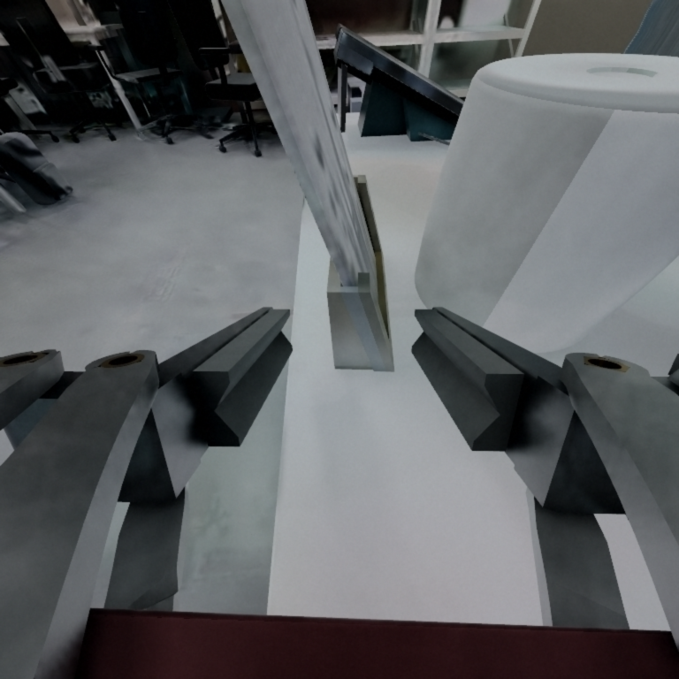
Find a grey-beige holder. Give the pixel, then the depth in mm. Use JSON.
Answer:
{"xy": [349, 338], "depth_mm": 119}

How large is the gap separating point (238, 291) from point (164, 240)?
2.424 feet

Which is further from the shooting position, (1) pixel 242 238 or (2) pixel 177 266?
(1) pixel 242 238

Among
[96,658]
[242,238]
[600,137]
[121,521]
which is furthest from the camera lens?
[242,238]

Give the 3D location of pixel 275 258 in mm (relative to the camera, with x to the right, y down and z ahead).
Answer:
(-361, -455, 1487)

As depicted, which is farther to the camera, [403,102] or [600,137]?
[403,102]

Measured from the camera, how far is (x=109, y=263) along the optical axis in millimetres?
1504

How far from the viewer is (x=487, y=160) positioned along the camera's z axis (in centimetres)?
9.9

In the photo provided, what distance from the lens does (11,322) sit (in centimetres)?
124.7

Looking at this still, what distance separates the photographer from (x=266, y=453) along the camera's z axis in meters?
0.853

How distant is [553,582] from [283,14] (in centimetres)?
13.0

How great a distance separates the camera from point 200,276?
4.631ft

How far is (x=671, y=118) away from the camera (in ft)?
0.225

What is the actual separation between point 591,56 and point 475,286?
112mm

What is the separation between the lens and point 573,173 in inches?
3.27

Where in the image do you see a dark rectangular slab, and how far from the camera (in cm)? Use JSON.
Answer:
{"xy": [354, 45], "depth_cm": 26.9}

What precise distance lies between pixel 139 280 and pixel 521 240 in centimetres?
174.9

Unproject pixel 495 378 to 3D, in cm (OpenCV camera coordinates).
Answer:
(3.2, 0.8, 5.4)

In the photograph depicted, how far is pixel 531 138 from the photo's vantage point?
8.5 cm
